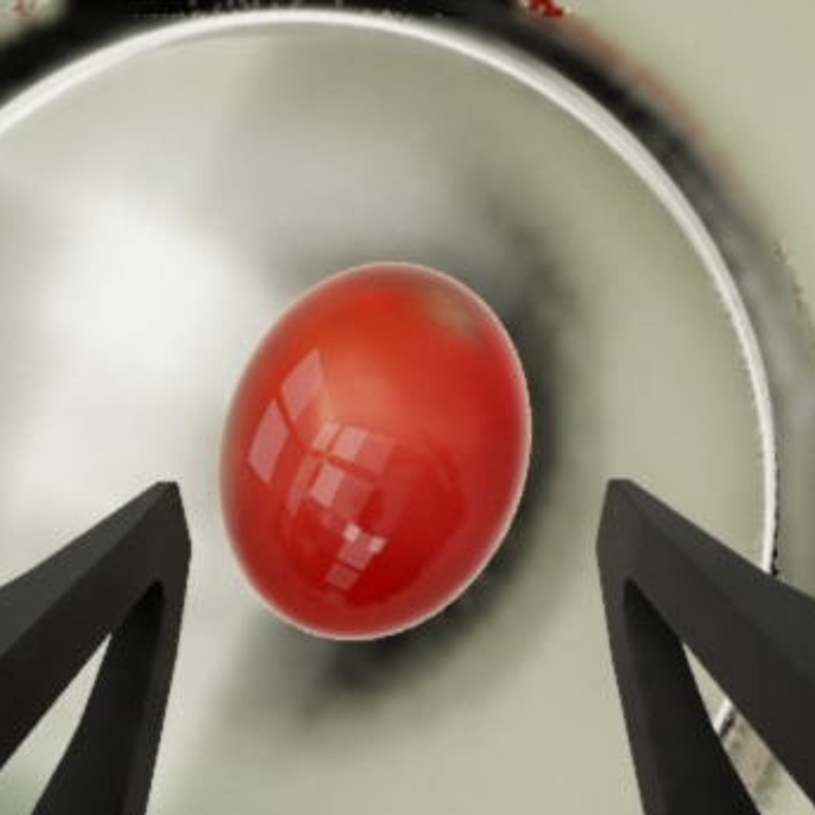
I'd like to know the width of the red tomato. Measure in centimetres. 5.5 centimetres.
